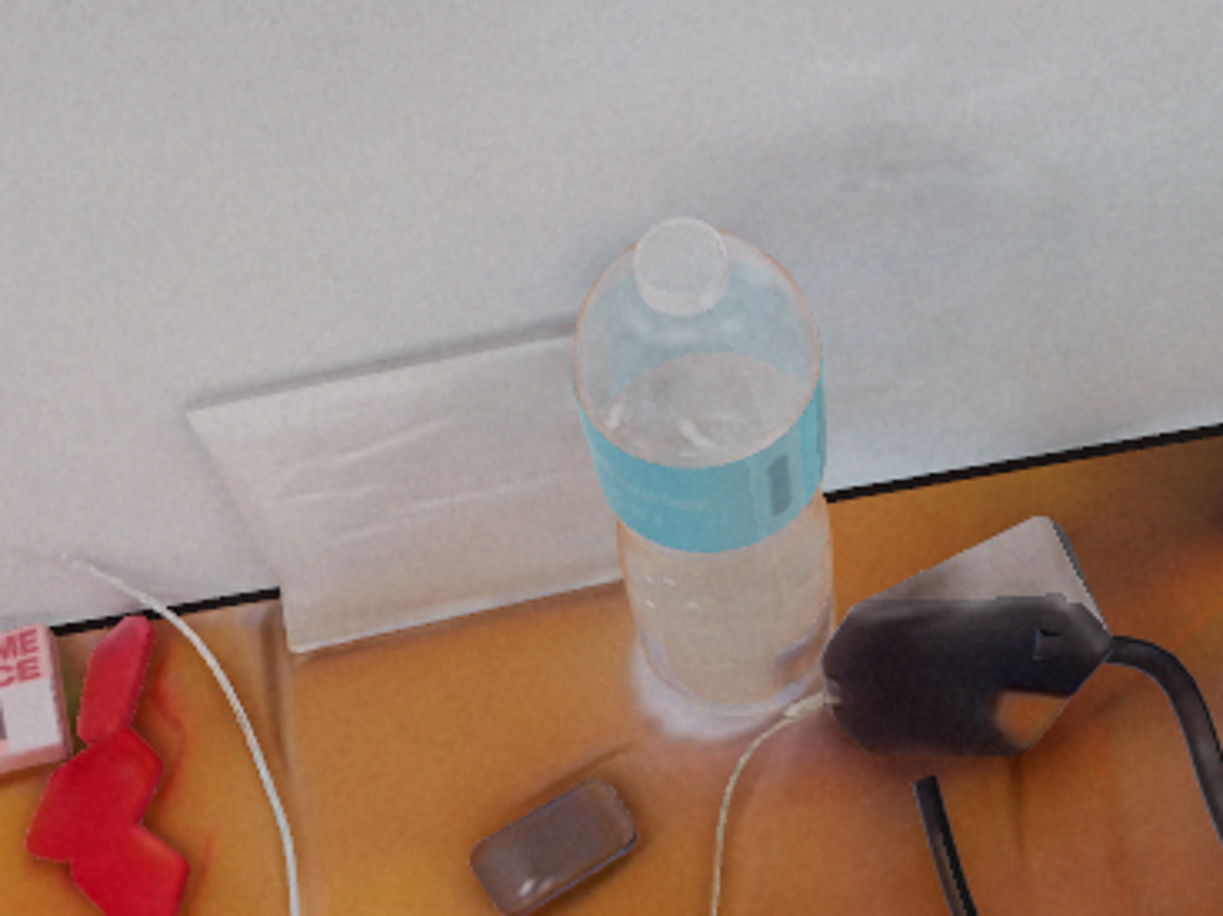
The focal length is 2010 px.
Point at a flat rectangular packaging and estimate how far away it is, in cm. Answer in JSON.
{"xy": [371, 504], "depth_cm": 91.2}
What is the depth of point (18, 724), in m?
0.957
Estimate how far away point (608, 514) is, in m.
0.943
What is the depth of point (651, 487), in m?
0.752
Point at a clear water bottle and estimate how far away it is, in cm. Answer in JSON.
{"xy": [728, 564], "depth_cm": 80.6}
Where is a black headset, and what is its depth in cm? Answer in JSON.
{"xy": [1018, 627], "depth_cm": 86.5}
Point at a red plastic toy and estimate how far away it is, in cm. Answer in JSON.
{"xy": [71, 814], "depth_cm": 94.2}
